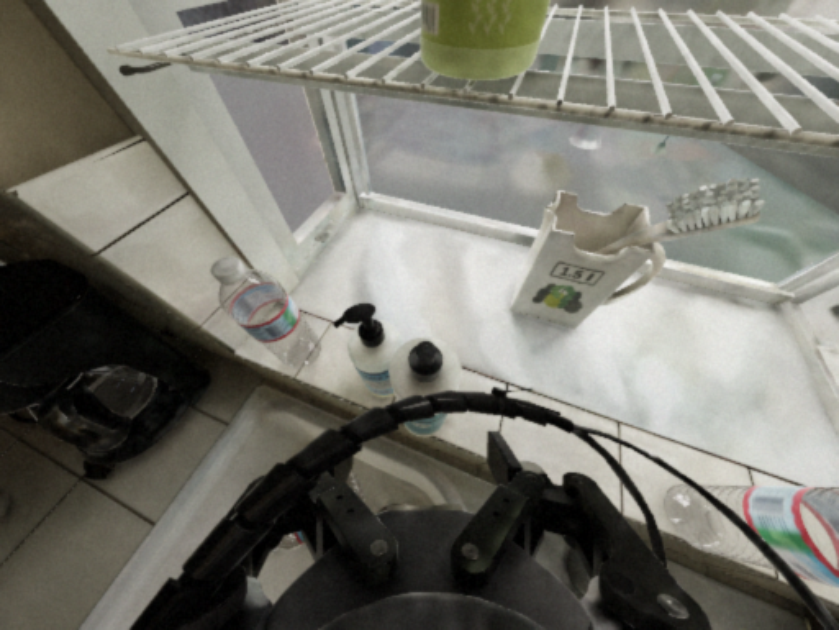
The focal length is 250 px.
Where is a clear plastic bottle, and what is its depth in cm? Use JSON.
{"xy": [244, 301], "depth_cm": 26.4}
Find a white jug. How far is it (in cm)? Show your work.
Position in the image: (567, 297)
Edges: (574, 329), (607, 213)
Size in pixels = sqrt((607 - 574)^2 + (329 - 213)^2) = 121 px
Real size ≈ 18.0 cm
Depth = focal length * real size / size in pixels = 250 * 18.0 / 121 = 37.2 cm
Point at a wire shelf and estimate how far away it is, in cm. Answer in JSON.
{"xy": [684, 114], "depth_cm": 15.9}
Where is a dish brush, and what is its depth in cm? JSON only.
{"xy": [697, 220], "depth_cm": 24.2}
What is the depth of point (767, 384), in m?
0.38
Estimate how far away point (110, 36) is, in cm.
20.4
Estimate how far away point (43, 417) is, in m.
0.29
